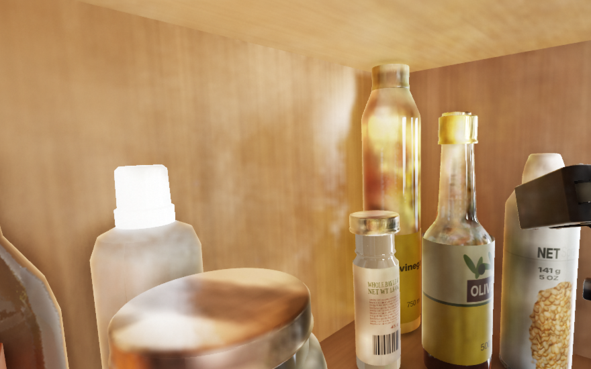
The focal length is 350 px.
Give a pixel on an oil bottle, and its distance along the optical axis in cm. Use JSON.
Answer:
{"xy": [466, 339], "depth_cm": 26.2}

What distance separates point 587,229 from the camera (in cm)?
28.3

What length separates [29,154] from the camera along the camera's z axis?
0.649 feet

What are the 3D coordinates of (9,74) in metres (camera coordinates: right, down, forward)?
(-0.140, -0.054, 0.191)

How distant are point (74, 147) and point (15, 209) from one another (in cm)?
4.1

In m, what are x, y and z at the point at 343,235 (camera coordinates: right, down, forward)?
(0.055, 0.057, 0.377)

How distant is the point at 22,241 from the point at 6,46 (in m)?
0.10

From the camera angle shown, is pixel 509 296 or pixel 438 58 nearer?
pixel 509 296

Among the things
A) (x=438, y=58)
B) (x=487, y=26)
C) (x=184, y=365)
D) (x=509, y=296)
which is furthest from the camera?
(x=438, y=58)

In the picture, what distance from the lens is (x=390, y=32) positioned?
257 millimetres

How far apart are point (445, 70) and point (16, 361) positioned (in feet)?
1.31

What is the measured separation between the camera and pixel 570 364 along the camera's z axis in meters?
0.27

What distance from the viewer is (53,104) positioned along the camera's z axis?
20.3 cm

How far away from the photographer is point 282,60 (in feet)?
1.01

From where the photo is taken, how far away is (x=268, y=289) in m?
0.14

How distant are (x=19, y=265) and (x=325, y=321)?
273 millimetres

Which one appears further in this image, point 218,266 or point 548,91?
point 548,91

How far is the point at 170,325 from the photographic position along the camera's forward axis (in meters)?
0.12
